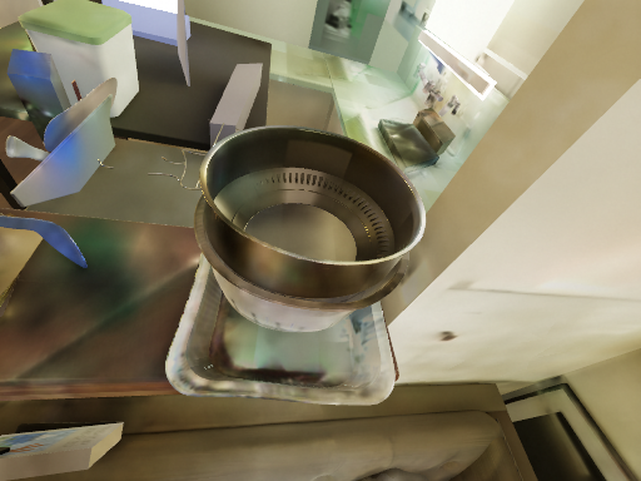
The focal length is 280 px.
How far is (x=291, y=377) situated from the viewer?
0.362 meters

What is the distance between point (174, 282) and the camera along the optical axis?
41.5 cm

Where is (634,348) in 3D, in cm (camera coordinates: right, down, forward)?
(81.1, 28.0, 72.0)

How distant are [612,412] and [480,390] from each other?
12.95 inches

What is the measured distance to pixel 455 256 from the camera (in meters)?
0.326

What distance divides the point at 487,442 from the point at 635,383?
0.417 m

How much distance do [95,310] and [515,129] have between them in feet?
1.728

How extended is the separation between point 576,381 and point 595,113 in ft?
3.313

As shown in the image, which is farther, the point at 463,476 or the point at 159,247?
the point at 463,476

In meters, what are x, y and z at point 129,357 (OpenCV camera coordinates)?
(-0.232, 0.142, 0.338)

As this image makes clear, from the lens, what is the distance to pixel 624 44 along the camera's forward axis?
19.2 centimetres

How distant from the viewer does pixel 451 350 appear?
1.922ft

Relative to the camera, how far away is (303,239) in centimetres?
37.1

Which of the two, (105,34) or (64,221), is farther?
(105,34)

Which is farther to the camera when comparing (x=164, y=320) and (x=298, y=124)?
(x=298, y=124)

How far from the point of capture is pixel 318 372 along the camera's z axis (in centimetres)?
38.1

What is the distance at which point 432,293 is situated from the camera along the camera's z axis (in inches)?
15.13
